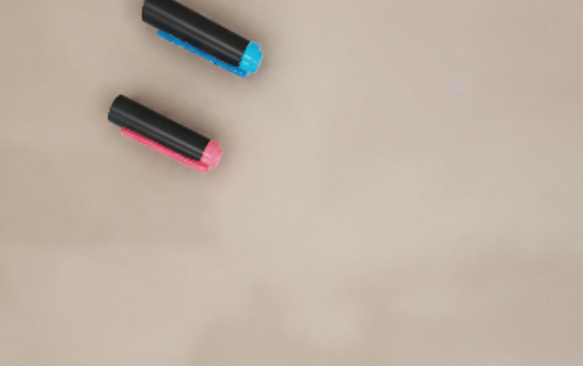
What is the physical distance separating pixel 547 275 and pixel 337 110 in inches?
4.33

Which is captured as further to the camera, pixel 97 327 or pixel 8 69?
pixel 97 327

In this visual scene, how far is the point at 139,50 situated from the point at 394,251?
0.120m

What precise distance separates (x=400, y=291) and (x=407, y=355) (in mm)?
32

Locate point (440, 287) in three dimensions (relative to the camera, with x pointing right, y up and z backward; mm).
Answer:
(62, -44, -161)

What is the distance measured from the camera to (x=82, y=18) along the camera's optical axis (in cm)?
14.2

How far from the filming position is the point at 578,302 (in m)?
0.162

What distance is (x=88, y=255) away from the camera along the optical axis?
0.526ft

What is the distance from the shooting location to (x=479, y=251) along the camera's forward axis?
0.518 ft

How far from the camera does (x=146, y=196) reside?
155mm

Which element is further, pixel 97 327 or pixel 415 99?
pixel 97 327

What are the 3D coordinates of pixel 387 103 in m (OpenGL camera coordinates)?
(0.034, 0.028, -0.147)

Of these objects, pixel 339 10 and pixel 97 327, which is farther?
pixel 97 327

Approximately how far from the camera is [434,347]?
0.167 metres

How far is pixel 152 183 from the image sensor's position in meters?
0.154

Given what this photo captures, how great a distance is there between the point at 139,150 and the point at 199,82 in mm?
34

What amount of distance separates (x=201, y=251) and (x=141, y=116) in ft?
0.183

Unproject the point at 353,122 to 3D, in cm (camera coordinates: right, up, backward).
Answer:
(2.2, 2.1, -14.8)

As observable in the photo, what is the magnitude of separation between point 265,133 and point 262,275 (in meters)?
0.057

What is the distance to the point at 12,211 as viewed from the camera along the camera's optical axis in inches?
6.18

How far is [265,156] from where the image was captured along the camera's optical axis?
151mm
